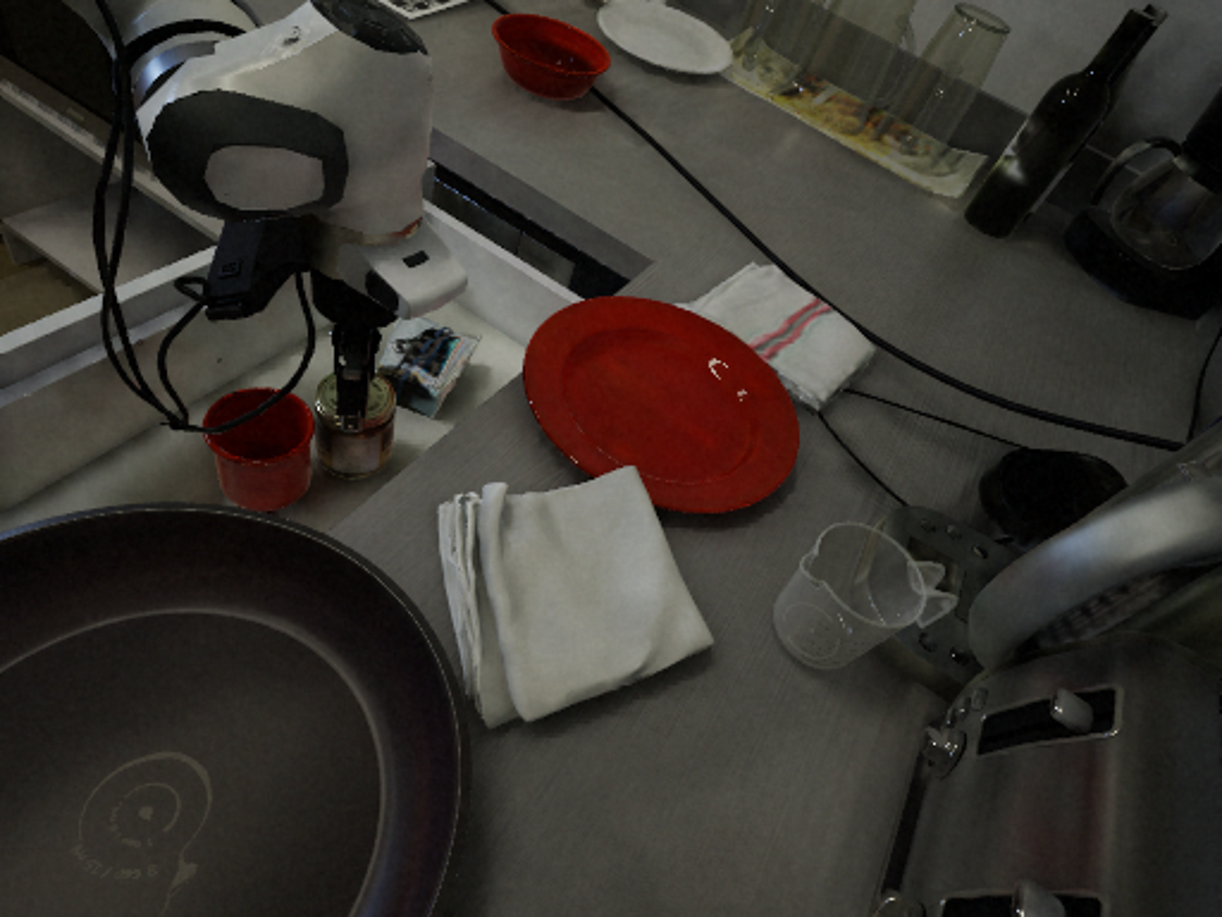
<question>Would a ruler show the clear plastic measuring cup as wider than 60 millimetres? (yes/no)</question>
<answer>Yes</answer>
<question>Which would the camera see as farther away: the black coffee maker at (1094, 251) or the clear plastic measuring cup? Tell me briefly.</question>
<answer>the black coffee maker</answer>
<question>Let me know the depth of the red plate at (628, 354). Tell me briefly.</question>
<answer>Roughly 712 millimetres from the viewpoint.</answer>
